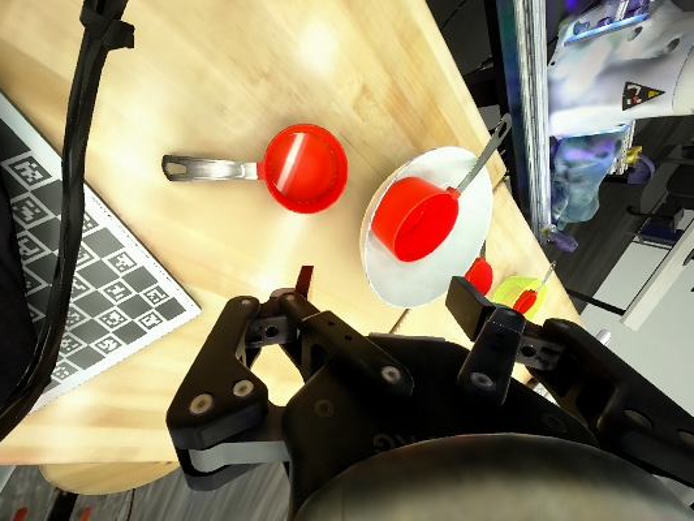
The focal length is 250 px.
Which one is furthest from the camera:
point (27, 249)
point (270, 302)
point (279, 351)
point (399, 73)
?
point (279, 351)

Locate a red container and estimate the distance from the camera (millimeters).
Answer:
[307,162], 238 millimeters

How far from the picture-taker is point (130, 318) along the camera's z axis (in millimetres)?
213

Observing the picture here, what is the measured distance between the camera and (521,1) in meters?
0.348

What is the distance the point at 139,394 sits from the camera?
24.9 cm

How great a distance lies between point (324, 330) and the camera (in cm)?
8.5

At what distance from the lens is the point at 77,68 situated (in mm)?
70

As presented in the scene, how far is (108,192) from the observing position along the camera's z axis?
0.589ft

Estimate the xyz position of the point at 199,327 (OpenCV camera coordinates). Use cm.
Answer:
(-16.2, 7.3, 25.6)

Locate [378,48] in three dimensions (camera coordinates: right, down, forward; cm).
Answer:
(2.7, -20.5, 24.3)

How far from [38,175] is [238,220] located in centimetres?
13.5

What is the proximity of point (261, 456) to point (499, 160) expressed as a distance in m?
0.457

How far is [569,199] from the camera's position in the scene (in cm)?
52.9

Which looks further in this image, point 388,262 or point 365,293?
point 365,293

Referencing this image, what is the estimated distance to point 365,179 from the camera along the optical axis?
28.9 centimetres

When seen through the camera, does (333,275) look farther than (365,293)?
No

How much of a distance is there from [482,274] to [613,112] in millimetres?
288

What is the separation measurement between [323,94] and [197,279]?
217 millimetres
